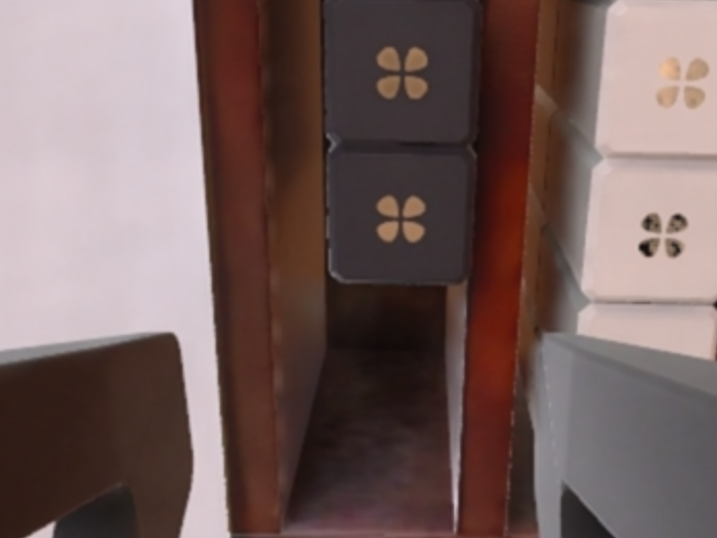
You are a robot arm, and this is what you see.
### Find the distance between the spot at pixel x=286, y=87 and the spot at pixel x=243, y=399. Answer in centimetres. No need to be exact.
Roughly 5 cm.

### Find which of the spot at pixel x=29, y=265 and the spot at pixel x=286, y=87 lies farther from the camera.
Probably the spot at pixel x=29, y=265.

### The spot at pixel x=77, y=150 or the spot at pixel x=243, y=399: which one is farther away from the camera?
The spot at pixel x=77, y=150 is more distant.

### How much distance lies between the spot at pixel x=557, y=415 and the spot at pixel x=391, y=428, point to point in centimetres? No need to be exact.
My estimate is 12 cm.

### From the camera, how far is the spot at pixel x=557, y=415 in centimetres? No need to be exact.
6 cm from the camera.

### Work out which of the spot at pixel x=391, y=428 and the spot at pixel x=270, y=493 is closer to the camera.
Looks like the spot at pixel x=270, y=493.

